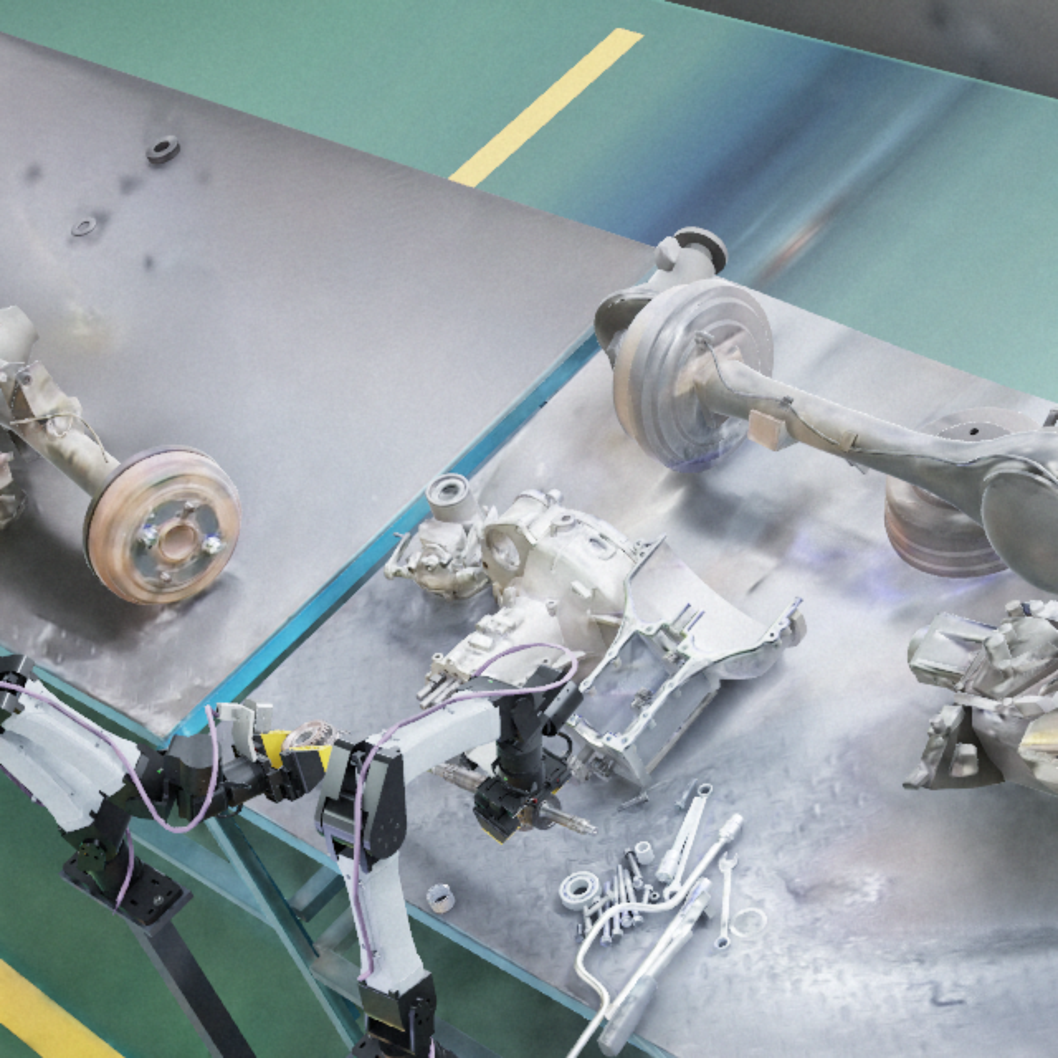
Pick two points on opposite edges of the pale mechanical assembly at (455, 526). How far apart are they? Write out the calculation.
True size ~ 15.8 cm
Edge pixels: (431, 591), (470, 486)
Apparent size = sqrt((470 - 431)**2 + (591 - 486)**2) = 112 px
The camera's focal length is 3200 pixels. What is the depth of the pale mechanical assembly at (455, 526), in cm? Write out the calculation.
Distance = focal length * true size / apparent size = 3200 * 15.8 / 112 = 451.4 cm
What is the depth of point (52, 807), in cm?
422.7
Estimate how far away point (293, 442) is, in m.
4.95
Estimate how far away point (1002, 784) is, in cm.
396.4
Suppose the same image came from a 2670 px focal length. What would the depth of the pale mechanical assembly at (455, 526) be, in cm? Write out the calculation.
Distance = focal length * true size / apparent size = 2670 * 15.8 / 112 = 376.7 cm
